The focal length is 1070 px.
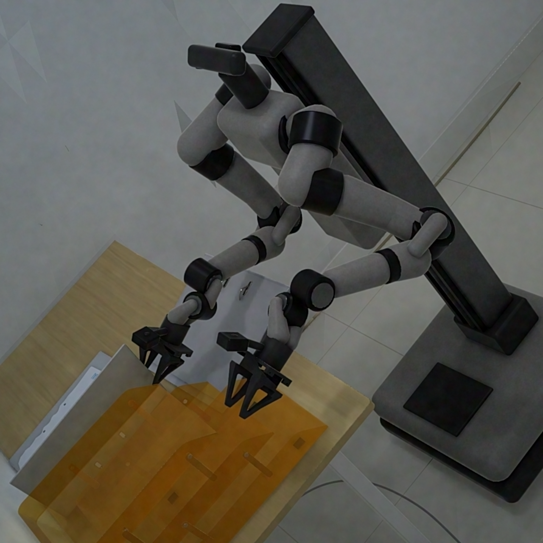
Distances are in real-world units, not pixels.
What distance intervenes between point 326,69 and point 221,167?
1.052 feet

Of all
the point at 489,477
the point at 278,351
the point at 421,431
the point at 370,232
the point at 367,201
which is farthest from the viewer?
the point at 421,431

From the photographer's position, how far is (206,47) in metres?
2.042

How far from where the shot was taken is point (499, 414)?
250.9cm

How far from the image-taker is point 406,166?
229.9 centimetres

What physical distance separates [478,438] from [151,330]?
2.773 ft

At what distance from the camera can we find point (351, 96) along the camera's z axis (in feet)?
7.119

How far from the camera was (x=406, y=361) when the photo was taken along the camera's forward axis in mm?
2794

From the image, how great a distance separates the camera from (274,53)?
2.039 meters

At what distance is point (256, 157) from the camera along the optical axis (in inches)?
84.72

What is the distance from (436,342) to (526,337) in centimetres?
25.4

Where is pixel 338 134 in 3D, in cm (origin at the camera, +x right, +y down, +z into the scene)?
(12.6, -25.6, 199.3)

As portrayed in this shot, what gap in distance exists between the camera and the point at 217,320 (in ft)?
7.796

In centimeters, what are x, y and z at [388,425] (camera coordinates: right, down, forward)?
(30.9, 40.7, 281.7)

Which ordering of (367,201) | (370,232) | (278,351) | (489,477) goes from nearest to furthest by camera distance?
(278,351)
(367,201)
(370,232)
(489,477)

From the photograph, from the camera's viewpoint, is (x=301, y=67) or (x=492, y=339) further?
(x=492, y=339)

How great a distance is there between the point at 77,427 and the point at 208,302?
1.189 ft

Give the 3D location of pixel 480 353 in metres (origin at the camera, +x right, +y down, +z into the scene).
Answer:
(0.521, 0.205, 2.665)

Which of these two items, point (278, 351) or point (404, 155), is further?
point (404, 155)

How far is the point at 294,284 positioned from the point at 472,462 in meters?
0.855

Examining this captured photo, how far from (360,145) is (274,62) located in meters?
0.260

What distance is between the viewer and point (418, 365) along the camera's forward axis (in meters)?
2.759

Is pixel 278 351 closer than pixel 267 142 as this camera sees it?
Yes
